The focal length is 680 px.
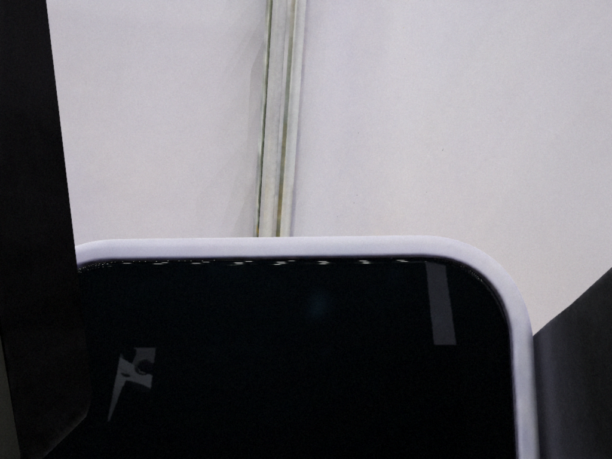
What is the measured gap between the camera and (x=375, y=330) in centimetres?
9.7

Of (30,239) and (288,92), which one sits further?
(288,92)

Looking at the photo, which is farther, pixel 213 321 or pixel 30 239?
pixel 213 321

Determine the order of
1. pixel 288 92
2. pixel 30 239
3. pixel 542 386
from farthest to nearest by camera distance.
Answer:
pixel 288 92 → pixel 542 386 → pixel 30 239

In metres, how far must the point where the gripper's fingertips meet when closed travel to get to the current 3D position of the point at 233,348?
0.014

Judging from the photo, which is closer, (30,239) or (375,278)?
(30,239)

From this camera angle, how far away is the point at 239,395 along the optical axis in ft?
0.314

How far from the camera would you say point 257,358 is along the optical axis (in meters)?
0.096

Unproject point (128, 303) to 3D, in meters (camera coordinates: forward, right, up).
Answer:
(0.098, -0.025, -0.011)

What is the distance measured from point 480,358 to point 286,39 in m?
0.564

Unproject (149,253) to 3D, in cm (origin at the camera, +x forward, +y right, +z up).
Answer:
(9.8, -2.2, -0.3)

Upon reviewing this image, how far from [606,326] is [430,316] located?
0.027 m

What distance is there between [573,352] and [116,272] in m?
0.063

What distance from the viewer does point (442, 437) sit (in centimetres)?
9.5

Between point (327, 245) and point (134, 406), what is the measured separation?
35 millimetres

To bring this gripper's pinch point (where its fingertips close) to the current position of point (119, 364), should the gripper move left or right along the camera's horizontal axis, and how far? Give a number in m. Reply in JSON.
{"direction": "left", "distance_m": 0.021}

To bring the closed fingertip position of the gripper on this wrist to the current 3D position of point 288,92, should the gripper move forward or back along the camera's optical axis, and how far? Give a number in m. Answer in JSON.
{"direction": "forward", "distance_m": 0.524}

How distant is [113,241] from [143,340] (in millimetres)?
15

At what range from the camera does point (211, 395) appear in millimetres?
96

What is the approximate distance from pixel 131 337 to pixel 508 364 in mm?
54

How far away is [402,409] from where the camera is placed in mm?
95

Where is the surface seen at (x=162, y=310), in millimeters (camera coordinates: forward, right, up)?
(97, -20, -12)

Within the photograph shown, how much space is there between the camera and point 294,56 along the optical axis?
62.2cm

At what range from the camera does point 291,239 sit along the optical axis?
3.87 inches

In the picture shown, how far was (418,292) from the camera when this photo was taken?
3.84 inches

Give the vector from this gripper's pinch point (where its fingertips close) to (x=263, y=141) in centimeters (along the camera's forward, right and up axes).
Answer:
(54.1, -3.5, 10.3)

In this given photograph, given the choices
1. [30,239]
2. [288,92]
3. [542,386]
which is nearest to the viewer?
[30,239]
